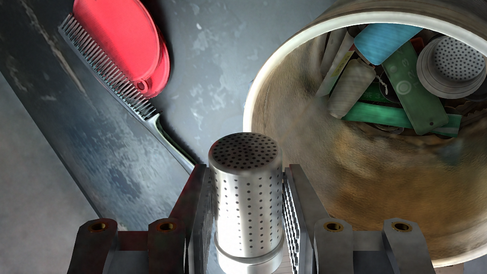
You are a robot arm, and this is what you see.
Prompt: Along the gripper's pointing direction, would the small grey cylinder at (350,81) lie beyond a 0.19 m advance? Write 1 for yes and 0 for no.
Response: 0

Prompt: Left or right: where is the black comb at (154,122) relative to the jaws? Tell me briefly.
Response: Left, as far as I can tell.

Prompt: What two moves in the plane at right angles to the fingers would put the TCP in line with the small grey cylinder at (350,81) in m? Answer in a sentence.
Response: Translate 0.075 m right and 0.023 m up.

